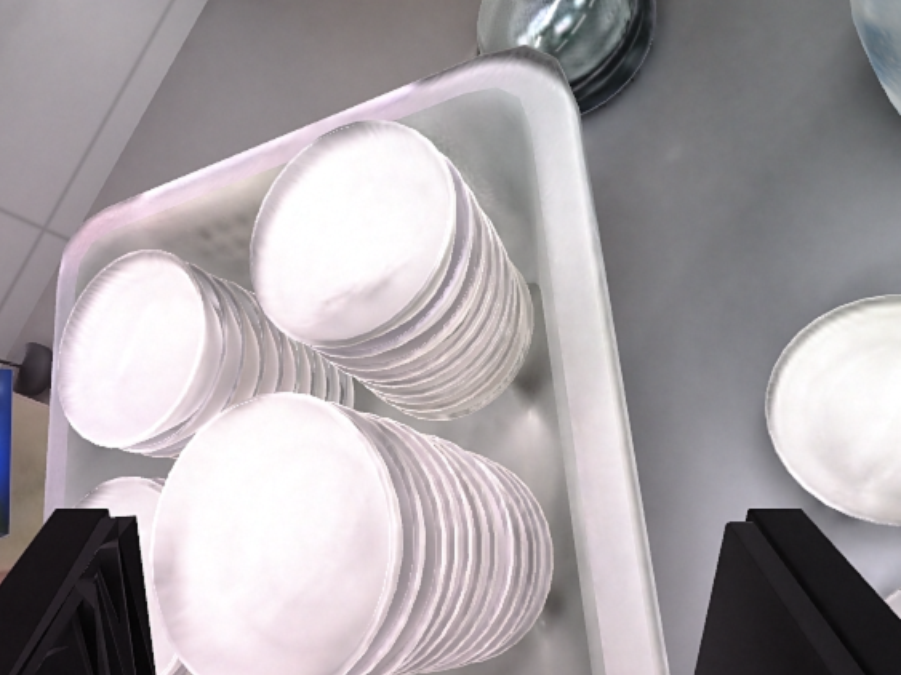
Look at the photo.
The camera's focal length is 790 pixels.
In the tool frame, what is the left/right and up/down move toward the point at (x=869, y=29)? -> Right 5 inches, up 3 inches
Along the direction of approach, how far does the point at (x=272, y=208) lie ahead of the tips? -> 7 inches
Left or right of the claw is the point at (x=272, y=208)? -> Left
How far ahead of the fingertips, along the gripper's axis, is the point at (x=869, y=29)? -> 7 inches
